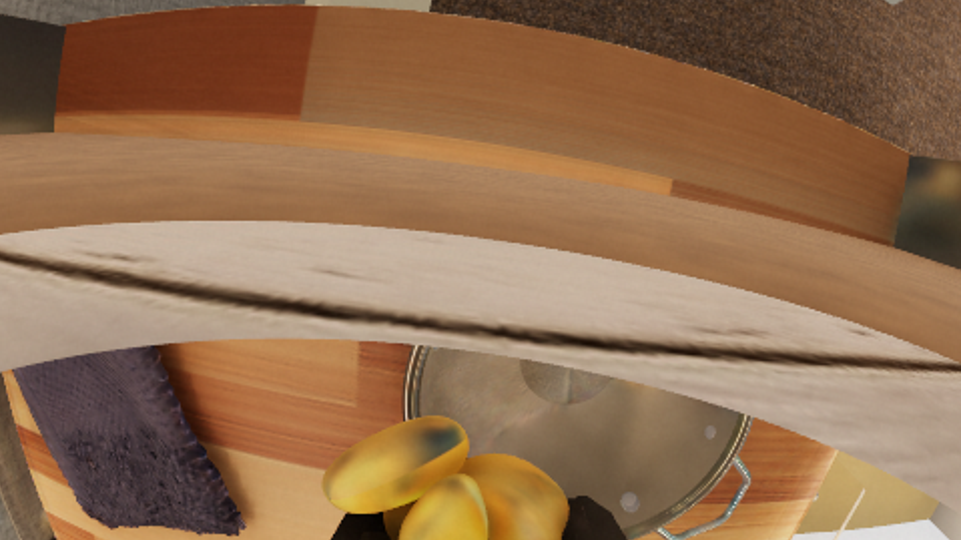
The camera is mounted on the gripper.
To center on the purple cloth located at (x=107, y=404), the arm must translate left.
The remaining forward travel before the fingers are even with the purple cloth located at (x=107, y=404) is 2 inches.
